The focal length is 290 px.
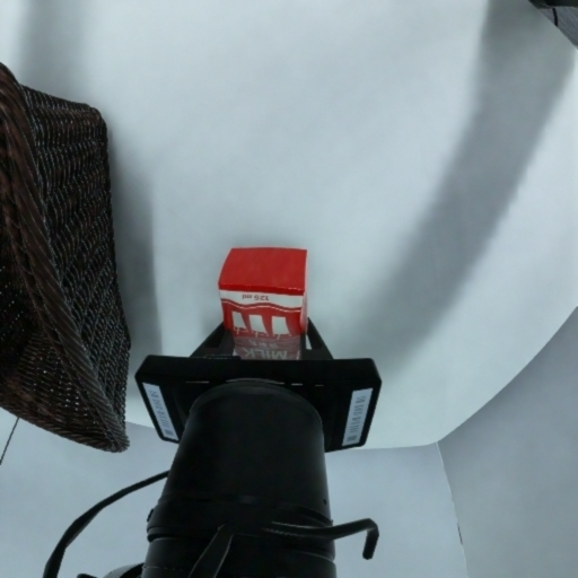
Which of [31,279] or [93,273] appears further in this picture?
[93,273]

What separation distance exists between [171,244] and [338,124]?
0.138m

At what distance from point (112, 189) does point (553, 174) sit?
33.9cm

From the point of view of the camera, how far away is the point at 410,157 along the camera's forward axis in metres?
0.162

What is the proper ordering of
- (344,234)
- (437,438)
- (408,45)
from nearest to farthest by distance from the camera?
(408,45) < (344,234) < (437,438)

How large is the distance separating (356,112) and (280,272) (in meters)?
0.104

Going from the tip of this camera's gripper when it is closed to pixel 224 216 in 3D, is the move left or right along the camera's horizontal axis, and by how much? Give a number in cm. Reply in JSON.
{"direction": "left", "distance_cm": 2.8}

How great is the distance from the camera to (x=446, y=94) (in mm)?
134

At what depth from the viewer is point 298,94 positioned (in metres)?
0.140

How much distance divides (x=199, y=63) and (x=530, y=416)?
548 millimetres

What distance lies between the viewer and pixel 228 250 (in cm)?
20.3

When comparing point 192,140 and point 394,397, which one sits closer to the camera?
point 192,140

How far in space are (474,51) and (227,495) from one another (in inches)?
9.63

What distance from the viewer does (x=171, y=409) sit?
0.118 meters

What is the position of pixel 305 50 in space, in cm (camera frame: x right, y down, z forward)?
(0.9, -13.0, 12.3)

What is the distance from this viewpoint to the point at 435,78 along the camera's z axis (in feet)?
0.422

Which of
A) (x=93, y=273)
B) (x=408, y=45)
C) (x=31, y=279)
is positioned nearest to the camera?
(x=31, y=279)

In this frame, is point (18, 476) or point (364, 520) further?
point (18, 476)

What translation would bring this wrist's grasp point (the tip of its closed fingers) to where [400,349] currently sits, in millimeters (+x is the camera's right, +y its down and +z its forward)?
(127, 40, 72)

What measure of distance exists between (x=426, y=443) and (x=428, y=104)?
21.82 inches

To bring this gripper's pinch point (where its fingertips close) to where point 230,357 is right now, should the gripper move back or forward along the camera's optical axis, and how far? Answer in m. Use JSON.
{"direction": "back", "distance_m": 0.075}

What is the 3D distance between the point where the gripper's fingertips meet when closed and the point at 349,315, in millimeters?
77

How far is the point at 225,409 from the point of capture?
0.304 feet

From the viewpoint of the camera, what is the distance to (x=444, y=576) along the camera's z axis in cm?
27.4

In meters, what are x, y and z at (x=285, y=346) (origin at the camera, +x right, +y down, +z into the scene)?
(-0.003, 0.036, 0.185)

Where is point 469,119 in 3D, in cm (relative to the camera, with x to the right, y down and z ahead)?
(11.6, -11.0, 14.2)

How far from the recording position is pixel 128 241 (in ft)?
0.638
